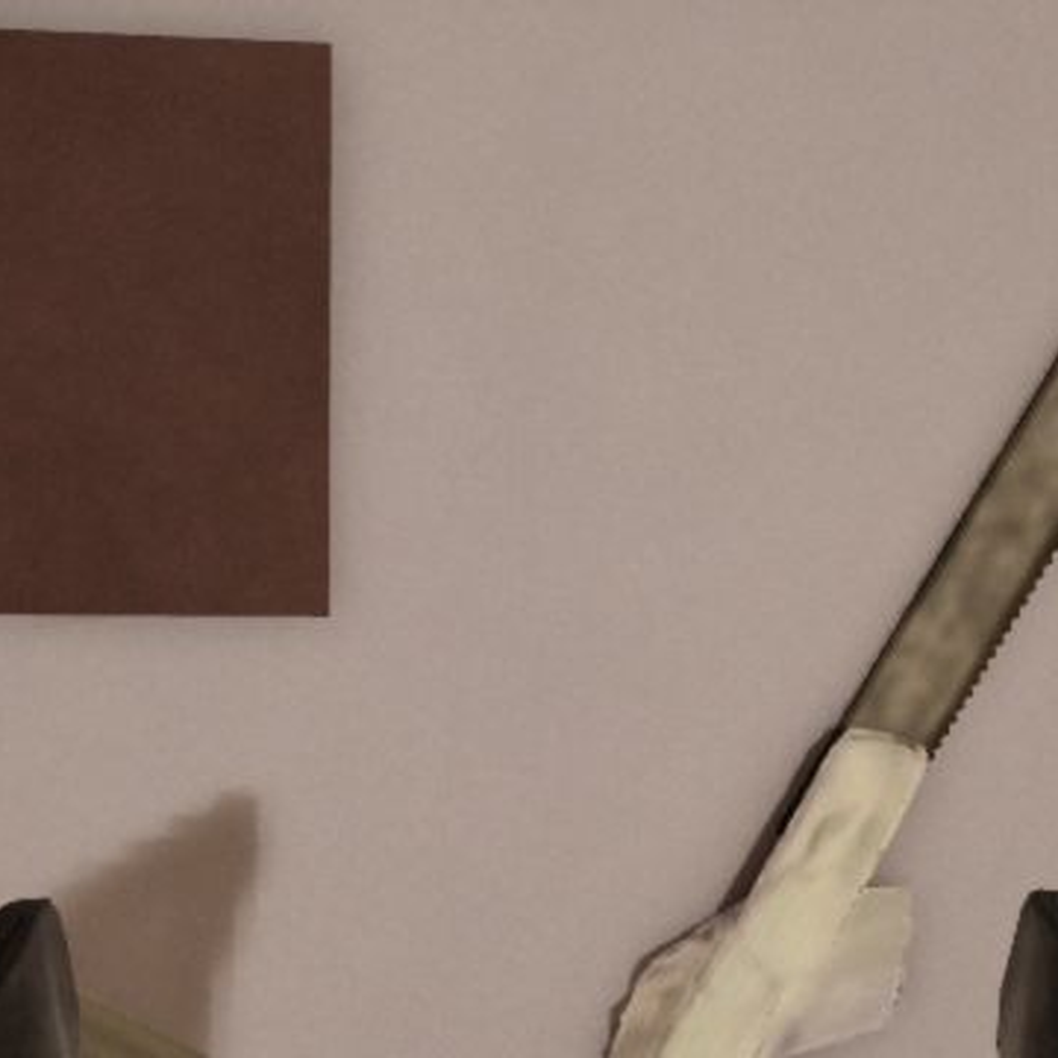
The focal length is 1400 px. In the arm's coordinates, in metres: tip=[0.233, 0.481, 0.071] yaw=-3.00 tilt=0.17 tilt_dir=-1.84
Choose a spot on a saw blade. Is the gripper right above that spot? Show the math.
Saw blade: at (803, 933)
Where the gripper would land: (436, 397)
Offset right in the picture ≈ 0.071 m
Offset up in the picture ≈ -0.109 m
Picture right, in the arm's axes = (cos(yaw), sin(yaw)) = (cos(-3.00), sin(-3.00)) = (-0.990, -0.141)
Picture up, in the arm's axes = (-sin(yaw), cos(yaw)) = (0.141, -0.990)
Move = offset right × picture right + offset up × picture up = 0.071 × (-0.990, -0.141) + (-0.109) × (0.141, -0.990) = (-0.086, 0.098) m
Target = tip + move = (0.233, 0.481) + (-0.086, 0.098) = (0.147, 0.579) m
Distance to move = √((-0.086)² + 0.098²) = 0.130 m
Lined up (within 0.02 m)? 0.130 ≥ 0.02, so no
